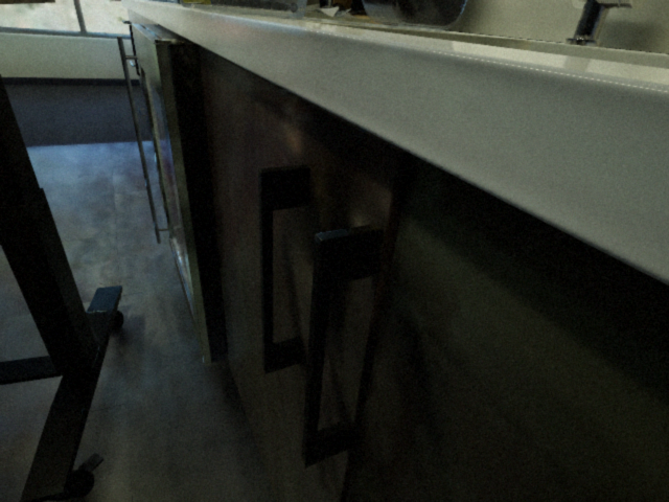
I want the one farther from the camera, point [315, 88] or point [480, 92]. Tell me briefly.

Looking at point [315, 88] and point [480, 92], the one further back is point [315, 88].

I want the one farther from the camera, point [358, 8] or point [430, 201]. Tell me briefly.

Looking at point [358, 8] and point [430, 201], the one further back is point [358, 8].

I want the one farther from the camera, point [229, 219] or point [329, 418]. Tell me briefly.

Looking at point [229, 219] and point [329, 418], the one further back is point [229, 219].

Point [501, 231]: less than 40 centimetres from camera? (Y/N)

Y

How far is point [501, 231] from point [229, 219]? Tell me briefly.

The direct distance between point [501, 231] and point [229, 219] works out to 52.8 centimetres.

